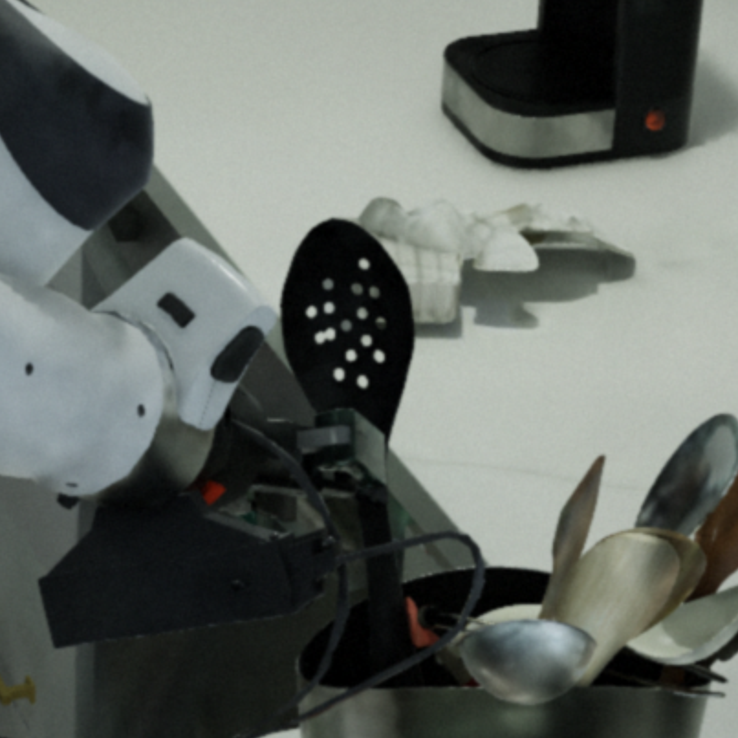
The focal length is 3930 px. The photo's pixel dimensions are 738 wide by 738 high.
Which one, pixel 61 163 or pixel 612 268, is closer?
pixel 61 163

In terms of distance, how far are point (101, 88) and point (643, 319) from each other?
0.926 m

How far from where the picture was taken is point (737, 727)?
2241mm

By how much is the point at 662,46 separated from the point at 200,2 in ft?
1.392

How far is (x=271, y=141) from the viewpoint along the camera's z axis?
2870 millimetres

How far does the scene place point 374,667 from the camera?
205.0cm

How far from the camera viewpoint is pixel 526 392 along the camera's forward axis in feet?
8.420

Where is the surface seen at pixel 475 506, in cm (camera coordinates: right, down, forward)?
(6.6, 8.5, 243.8)

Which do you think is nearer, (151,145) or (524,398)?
(151,145)

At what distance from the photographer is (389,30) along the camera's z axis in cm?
305.3

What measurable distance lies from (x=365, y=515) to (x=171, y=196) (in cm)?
79.0

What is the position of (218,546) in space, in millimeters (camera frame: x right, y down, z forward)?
(-70, 83, 1847)

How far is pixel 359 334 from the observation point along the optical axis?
2.070m

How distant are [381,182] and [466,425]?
0.348 metres

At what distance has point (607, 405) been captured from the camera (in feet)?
8.390

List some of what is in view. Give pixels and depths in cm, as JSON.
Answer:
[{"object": "steel ladle", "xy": [544, 671], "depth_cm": 187.7}, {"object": "black slotted spoon", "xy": [339, 246], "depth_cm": 204.7}, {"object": "steel spoon", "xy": [711, 467], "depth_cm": 204.4}, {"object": "wooden spoon", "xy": [619, 583], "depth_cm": 191.5}]

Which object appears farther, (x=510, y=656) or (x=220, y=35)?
(x=220, y=35)

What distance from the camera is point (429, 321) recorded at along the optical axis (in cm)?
262.6
